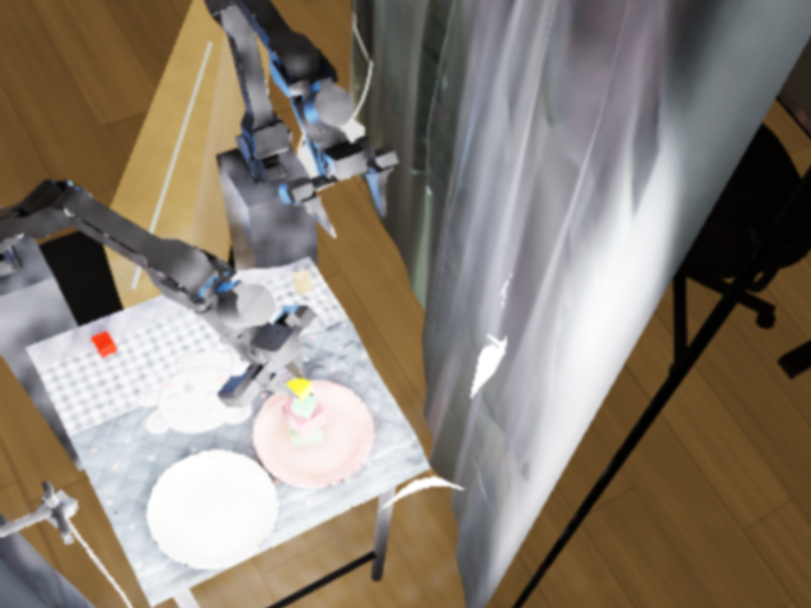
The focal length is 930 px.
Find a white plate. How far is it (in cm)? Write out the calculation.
Pixel: (217, 521)
Edge pixels: (147, 510), (276, 510)
Span in pixels = 276 - 147 = 129 px
True span ≈ 19.6 cm
Depth = focal length · true span / span in pixels = 930 · 19.6 / 129 = 141.3 cm
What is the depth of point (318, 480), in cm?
155.0
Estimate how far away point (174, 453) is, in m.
1.536
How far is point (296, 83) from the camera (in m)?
1.360
